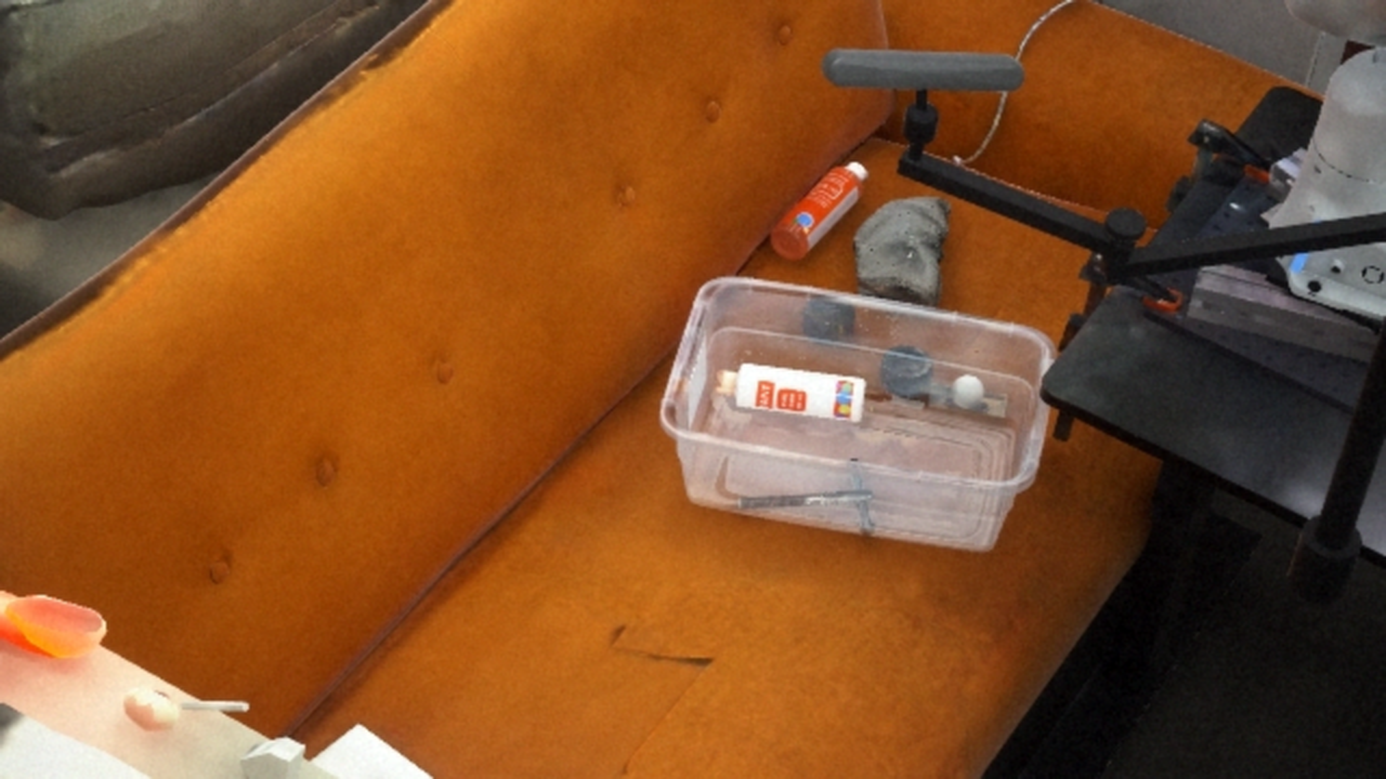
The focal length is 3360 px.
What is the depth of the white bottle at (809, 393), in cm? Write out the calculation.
True size ≈ 14.3 cm
Opposite edges: (736, 384), (863, 400)
Apparent size = sqrt((863 - 736)^2 + (400 - 384)^2) = 128 px
Depth = focal length * true size / apparent size = 3360 * 14.3 / 128 = 375.4 cm
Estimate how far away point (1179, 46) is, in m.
4.075
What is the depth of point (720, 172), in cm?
381.9
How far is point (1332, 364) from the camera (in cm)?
345.0
